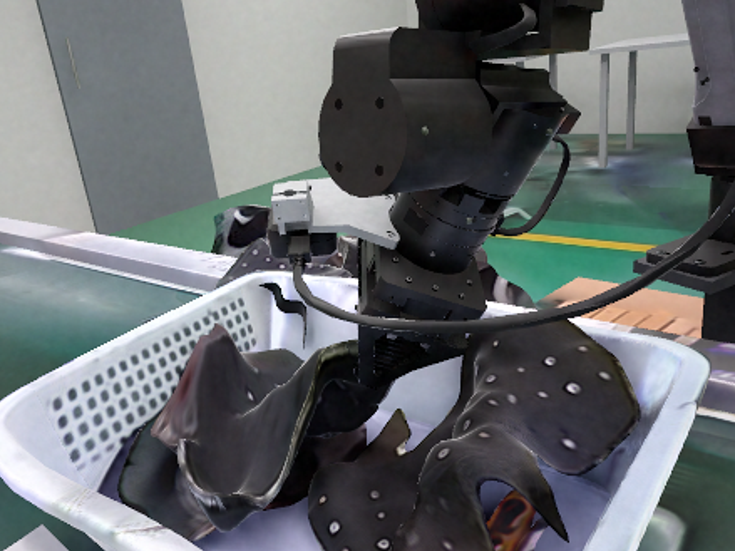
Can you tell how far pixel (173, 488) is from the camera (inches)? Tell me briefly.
About 17.9 inches.
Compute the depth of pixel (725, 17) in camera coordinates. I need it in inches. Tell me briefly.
Its depth is about 20.1 inches.
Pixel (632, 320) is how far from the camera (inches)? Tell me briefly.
Depth: 42.0 inches.
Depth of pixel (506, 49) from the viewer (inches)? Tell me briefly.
11.7 inches.
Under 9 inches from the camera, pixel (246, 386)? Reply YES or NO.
NO.
